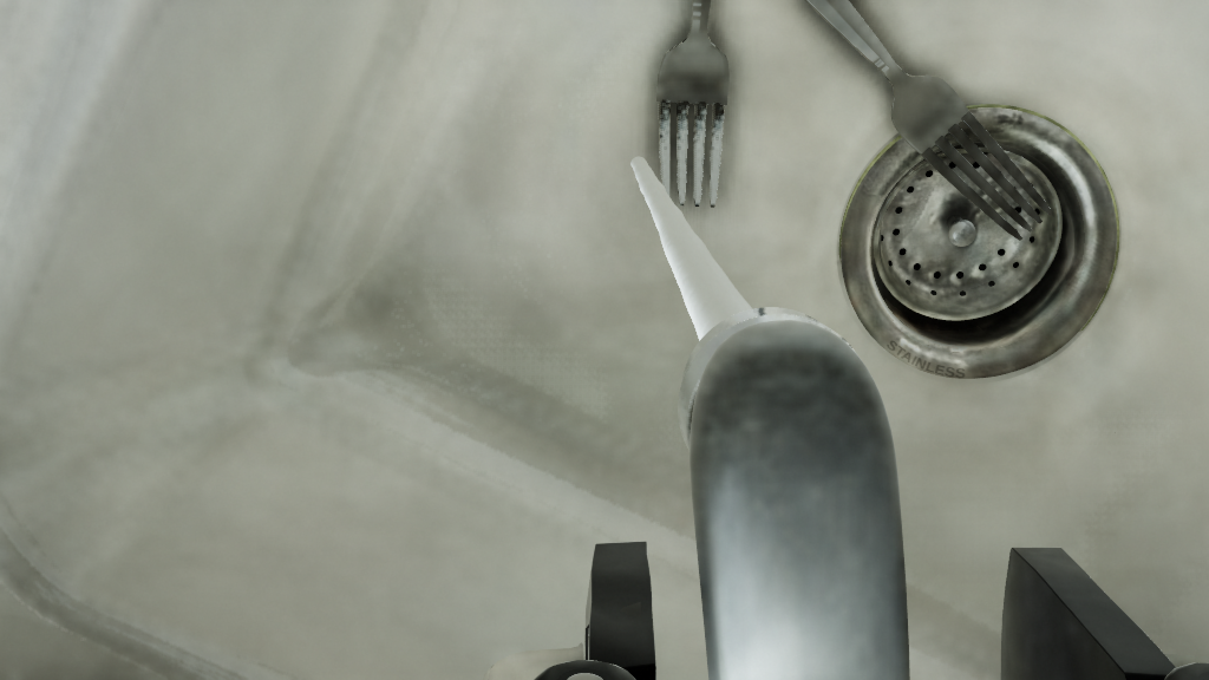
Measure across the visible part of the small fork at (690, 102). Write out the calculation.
Actual size ~ 2.7 cm
Edge pixels: (656, 99), (724, 105)
Apparent size = sqrt((724 - 656)**2 + (105 - 99)**2) = 68 px
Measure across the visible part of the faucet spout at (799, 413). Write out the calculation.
Actual size ~ 2.6 cm
Edge pixels: (681, 432), (883, 401)
Apparent size = sqrt((883 - 681)**2 + (432 - 401)**2) = 204 px
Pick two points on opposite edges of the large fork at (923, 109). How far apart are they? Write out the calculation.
Actual size ~ 2.7 cm
Edge pixels: (898, 132), (951, 87)
Apparent size = sqrt((951 - 898)**2 + (132 - 87)**2) = 70 px
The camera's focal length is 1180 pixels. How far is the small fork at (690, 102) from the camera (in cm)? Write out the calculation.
Depth = focal length * actual size / apparent size = 1180 * 2.7 / 68 = 46.9 cm
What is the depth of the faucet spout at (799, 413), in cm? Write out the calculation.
Depth = focal length * actual size / apparent size = 1180 * 2.6 / 204 = 15.0 cm
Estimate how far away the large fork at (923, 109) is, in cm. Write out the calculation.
Depth = focal length * actual size / apparent size = 1180 * 2.7 / 70 = 45.5 cm
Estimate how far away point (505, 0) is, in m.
0.46
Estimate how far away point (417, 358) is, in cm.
48.4
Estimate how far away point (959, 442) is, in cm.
50.1
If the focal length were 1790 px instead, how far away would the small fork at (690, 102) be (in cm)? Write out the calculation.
Depth = focal length * actual size / apparent size = 1790 * 2.7 / 68 = 71.1 cm
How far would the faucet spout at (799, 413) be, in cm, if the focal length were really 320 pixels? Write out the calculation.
Depth = focal length * actual size / apparent size = 320 * 2.6 / 204 = 4.1 cm
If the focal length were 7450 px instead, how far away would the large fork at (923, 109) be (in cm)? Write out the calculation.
Depth = focal length * actual size / apparent size = 7450 * 2.7 / 70 = 287.4 cm
